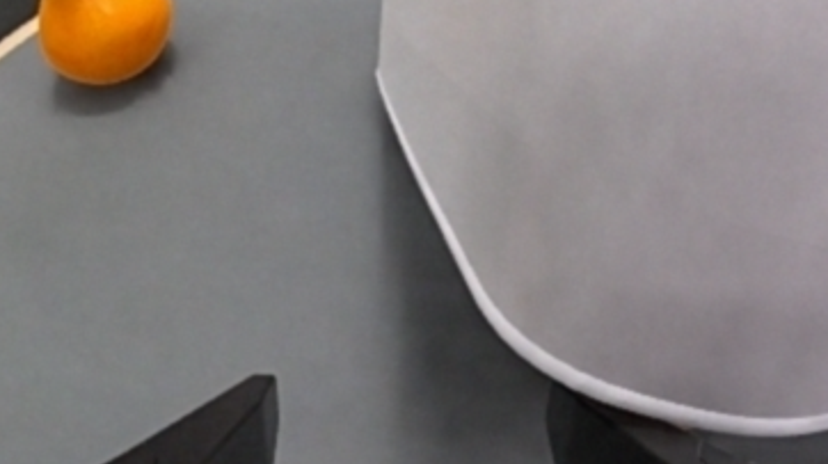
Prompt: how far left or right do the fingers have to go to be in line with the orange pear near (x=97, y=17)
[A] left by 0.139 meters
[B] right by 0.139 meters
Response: [A] left by 0.139 meters

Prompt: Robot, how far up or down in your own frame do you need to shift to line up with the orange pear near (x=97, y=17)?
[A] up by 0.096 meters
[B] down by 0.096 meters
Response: [A] up by 0.096 meters

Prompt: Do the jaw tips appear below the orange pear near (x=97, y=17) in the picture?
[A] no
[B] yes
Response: [B] yes

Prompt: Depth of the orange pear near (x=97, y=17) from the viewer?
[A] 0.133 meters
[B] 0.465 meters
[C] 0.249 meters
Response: [C] 0.249 meters

